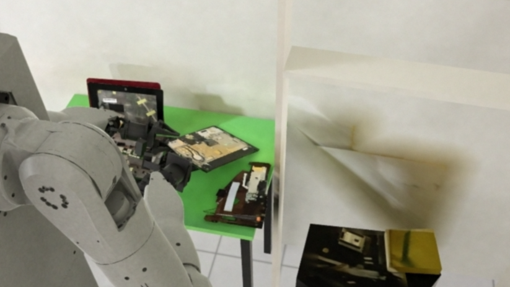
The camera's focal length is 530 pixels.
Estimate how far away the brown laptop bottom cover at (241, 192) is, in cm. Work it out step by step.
Physical span ≈ 14.7 cm
Edge pixels: (218, 189), (266, 196)
Span in pixels = √((266 − 218)² + (196 − 189)²) = 49 px
Depth = focal length × physical span ÷ span in pixels = 530 × 14.7 ÷ 49 = 159.0 cm
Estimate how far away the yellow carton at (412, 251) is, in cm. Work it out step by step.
Physical span ≈ 15.4 cm
Edge pixels: (385, 251), (437, 251)
Span in pixels = 437 − 385 = 52 px
Depth = focal length × physical span ÷ span in pixels = 530 × 15.4 ÷ 52 = 157.0 cm
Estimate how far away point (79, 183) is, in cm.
69.8
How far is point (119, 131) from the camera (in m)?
1.59
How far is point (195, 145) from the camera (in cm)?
163.2
